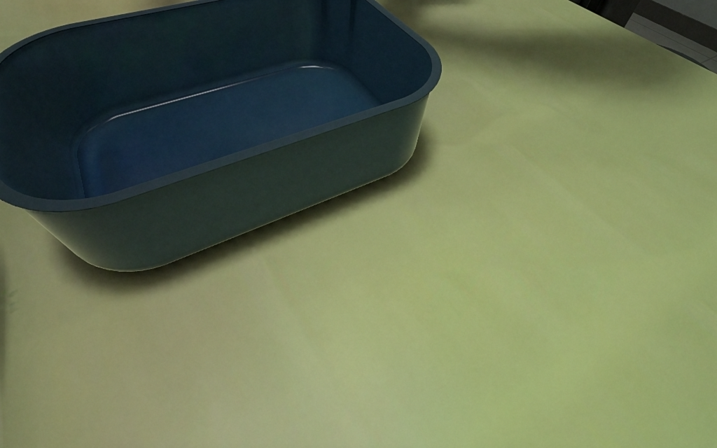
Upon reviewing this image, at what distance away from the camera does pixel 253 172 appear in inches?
7.33

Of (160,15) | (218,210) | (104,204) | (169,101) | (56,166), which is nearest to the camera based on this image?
(104,204)

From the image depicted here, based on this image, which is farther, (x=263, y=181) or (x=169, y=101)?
(x=169, y=101)

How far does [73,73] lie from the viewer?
248mm

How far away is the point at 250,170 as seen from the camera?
0.184 metres

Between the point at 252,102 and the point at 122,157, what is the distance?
10.1 centimetres

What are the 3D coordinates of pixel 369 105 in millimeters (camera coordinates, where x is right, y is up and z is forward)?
(9, 95, 300)

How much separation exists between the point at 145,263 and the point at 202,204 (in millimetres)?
48

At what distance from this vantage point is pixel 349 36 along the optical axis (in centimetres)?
30.2

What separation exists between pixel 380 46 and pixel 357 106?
0.047 metres

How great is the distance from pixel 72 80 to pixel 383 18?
0.705 feet

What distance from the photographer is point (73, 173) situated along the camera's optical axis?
236mm

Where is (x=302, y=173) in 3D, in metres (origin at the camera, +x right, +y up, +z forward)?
(-0.031, 0.028, 0.205)

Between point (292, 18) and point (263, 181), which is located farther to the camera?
point (292, 18)

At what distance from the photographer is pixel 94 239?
6.86 inches

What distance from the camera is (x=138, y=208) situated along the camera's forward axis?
167mm

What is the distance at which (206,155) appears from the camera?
10.22 inches

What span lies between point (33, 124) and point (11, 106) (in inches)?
0.58

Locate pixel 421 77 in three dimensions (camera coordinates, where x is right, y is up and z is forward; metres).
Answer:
(0.041, 0.095, 0.243)

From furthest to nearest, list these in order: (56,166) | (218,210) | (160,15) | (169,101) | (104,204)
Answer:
(169,101)
(160,15)
(56,166)
(218,210)
(104,204)

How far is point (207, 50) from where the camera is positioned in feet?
0.931

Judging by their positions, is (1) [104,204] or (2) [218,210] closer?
(1) [104,204]

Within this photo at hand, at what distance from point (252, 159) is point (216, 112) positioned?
13.4 centimetres
